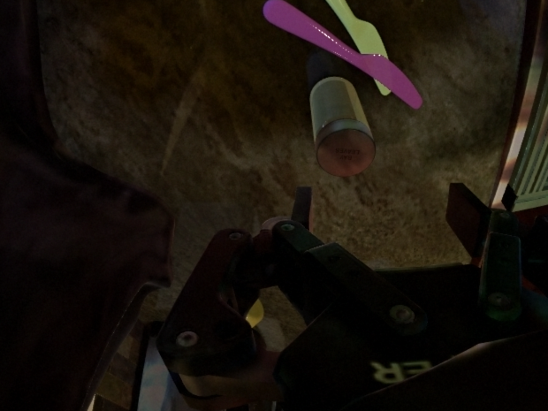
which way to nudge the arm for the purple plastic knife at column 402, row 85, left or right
right

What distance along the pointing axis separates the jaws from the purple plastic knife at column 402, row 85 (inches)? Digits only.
6.0

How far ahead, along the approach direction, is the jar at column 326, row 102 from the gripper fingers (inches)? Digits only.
4.3

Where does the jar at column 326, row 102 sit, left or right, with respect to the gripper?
left

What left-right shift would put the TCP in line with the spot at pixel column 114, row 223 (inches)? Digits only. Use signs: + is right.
-10.1

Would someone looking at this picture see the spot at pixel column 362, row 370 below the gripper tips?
yes

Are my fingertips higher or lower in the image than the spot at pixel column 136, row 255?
higher

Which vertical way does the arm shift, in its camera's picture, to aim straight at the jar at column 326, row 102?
up

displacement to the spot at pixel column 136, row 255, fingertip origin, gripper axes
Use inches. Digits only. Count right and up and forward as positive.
(-10.5, -6.4, +6.5)

